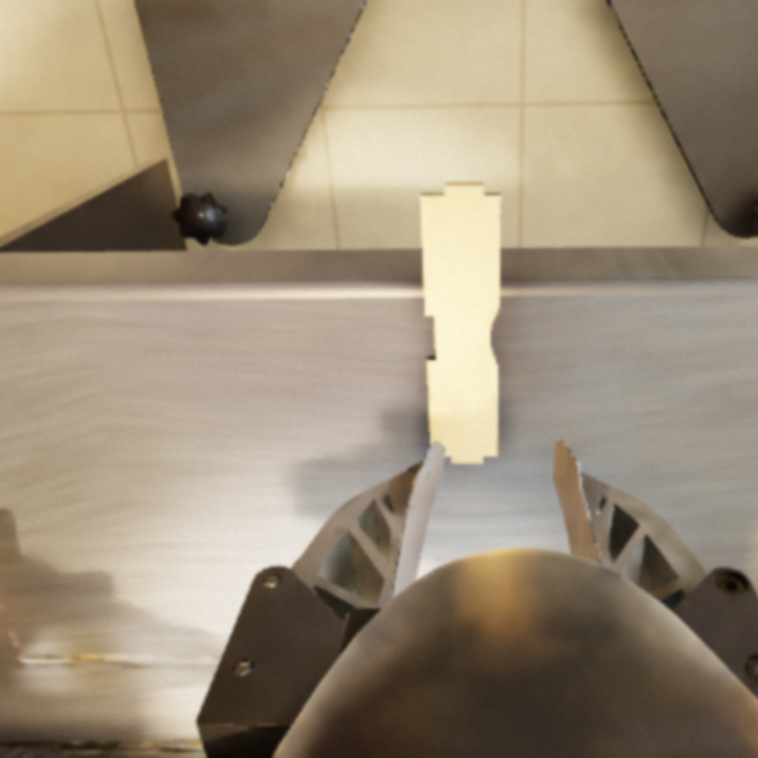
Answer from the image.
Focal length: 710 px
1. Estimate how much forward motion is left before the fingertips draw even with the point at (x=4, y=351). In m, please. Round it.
~0.03 m
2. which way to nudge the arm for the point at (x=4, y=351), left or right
Left
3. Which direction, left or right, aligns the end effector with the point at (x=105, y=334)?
Left
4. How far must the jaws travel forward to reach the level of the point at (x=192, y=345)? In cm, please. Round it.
~3 cm
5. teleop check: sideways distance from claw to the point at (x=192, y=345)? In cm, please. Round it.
Left by 9 cm
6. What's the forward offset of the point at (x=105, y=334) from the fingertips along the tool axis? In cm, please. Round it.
~3 cm
